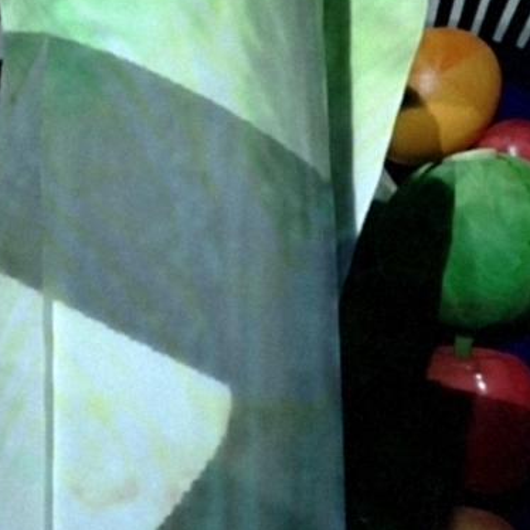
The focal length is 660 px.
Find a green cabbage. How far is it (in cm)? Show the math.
Position in the image: (500, 228)
Opposite edges: (457, 154), (500, 327)
Size in pixels = √((500 - 457)² + (327 - 154)²) = 178 px
Real size ≈ 9.8 cm
Depth = focal length · real size / size in pixels = 660 · 9.8 / 178 = 36.3 cm
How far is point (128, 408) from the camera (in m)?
0.11
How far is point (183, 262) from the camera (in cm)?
10.9
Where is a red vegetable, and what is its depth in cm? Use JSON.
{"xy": [449, 384], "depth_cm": 36.8}
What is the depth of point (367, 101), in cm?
16.8
